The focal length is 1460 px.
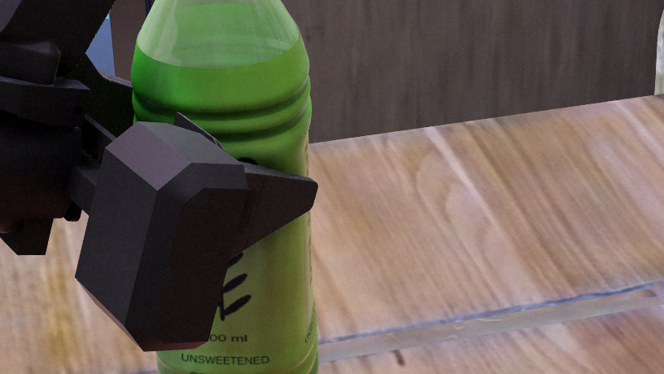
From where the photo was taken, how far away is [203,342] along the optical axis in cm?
44.7

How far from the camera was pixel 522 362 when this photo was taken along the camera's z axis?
0.722 metres

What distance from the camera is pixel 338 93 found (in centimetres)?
227.4

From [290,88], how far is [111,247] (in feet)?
0.324

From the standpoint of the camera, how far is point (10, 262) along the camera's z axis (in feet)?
2.662

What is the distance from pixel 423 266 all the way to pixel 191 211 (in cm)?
38.9

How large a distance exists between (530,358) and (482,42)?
5.285 feet

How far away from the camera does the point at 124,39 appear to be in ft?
6.723

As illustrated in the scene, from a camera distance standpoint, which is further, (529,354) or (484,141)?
(484,141)

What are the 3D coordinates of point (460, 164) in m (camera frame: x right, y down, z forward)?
(0.080, -0.014, 0.899)

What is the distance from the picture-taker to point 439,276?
2.592ft

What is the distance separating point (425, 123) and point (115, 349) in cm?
163.5

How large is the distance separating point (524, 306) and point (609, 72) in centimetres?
168.2

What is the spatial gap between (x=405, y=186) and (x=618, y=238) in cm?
13.4

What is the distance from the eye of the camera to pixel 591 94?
2.400 metres

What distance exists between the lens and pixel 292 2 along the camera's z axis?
218.0cm

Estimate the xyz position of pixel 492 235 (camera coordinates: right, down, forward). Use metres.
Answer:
(0.091, 0.027, 0.826)

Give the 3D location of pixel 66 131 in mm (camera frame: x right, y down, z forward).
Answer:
(-85, -18, 471)

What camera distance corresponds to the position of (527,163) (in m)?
0.898
